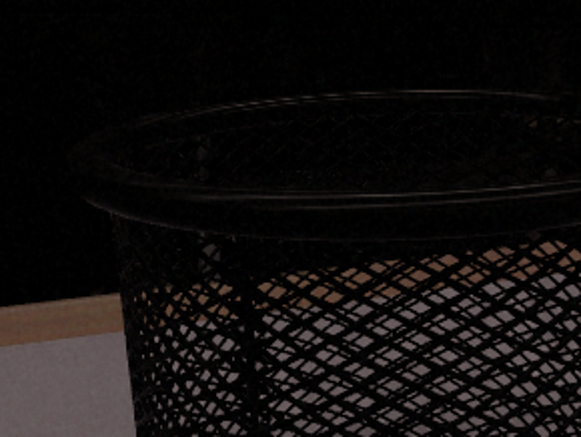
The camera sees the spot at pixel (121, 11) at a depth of 97.4 centimetres.
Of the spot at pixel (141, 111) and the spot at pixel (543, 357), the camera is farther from the spot at pixel (141, 111).
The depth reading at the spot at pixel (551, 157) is 177.6 centimetres.
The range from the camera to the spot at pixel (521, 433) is 8.9 centimetres.
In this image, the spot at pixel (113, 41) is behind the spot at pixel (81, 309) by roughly 153.1 centimetres.
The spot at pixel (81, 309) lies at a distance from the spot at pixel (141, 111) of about 162.4 centimetres.
